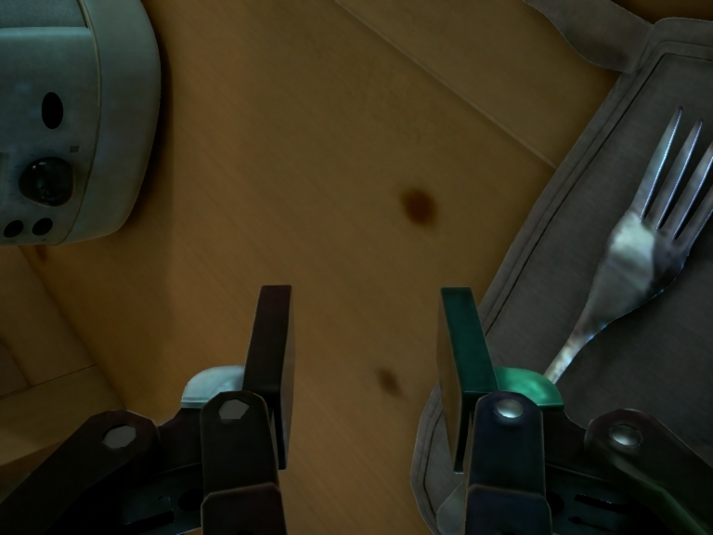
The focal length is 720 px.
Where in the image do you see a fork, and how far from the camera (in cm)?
[624, 262], 20.7 cm

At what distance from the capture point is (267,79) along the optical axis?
1.042ft

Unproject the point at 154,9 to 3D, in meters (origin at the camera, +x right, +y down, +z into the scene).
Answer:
(-0.104, -0.132, 0.368)

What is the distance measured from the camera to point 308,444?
1.139 feet

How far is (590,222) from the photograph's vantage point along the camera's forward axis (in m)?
0.21

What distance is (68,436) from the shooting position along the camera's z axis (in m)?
0.45

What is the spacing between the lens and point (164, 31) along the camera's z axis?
14.38 inches

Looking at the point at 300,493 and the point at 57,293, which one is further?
the point at 57,293

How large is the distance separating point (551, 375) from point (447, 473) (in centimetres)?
7.6

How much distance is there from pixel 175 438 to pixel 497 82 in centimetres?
16.6

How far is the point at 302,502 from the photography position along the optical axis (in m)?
0.36

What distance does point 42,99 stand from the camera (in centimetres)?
32.4

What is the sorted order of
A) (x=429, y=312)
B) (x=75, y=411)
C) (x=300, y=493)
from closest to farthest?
1. (x=429, y=312)
2. (x=300, y=493)
3. (x=75, y=411)

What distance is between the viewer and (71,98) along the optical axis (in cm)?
33.2

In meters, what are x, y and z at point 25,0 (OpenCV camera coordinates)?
(-0.149, -0.120, 0.322)

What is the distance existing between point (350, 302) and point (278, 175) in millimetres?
68

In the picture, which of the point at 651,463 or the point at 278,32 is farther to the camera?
the point at 278,32
